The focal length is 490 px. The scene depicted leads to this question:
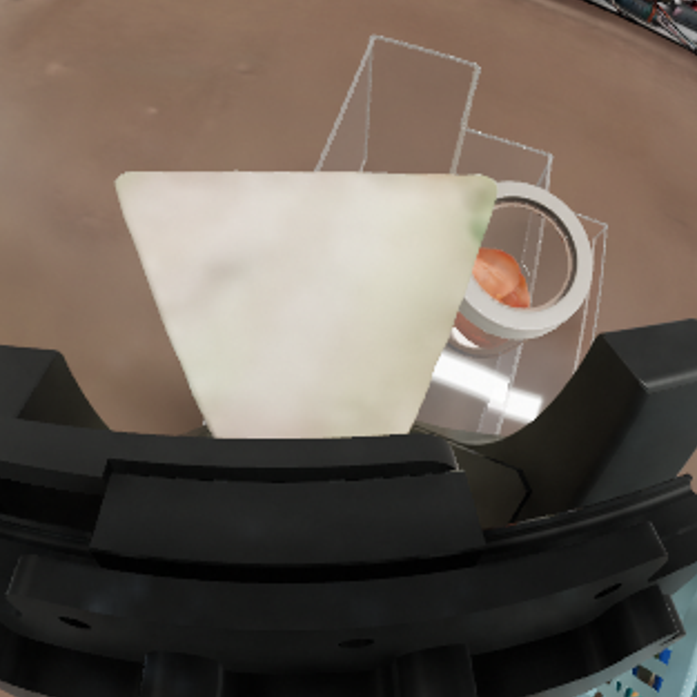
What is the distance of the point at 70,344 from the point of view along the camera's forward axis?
1.239ft

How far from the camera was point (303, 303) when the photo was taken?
5.36 inches

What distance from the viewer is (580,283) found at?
0.743 feet

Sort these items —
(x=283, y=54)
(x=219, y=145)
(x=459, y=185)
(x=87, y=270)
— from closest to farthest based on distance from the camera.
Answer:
(x=459, y=185) → (x=87, y=270) → (x=219, y=145) → (x=283, y=54)

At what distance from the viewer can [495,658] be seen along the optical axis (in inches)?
1.57

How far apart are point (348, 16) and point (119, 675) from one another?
596 millimetres

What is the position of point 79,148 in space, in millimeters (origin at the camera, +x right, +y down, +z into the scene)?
(-274, -193, 417)

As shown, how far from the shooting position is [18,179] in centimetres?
40.5

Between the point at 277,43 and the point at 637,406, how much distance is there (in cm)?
53.9

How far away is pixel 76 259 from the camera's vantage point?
0.393 meters

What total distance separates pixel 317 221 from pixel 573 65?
0.521 m

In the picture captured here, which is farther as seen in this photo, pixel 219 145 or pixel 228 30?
pixel 228 30

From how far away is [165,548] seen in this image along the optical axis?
0.033m

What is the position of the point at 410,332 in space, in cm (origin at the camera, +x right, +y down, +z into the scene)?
(1.7, -0.4, 13.8)

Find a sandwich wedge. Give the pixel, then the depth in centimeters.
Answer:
(257, 348), 13.3 centimeters

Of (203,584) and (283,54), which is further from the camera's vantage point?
(283,54)

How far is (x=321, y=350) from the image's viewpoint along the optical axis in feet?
0.443
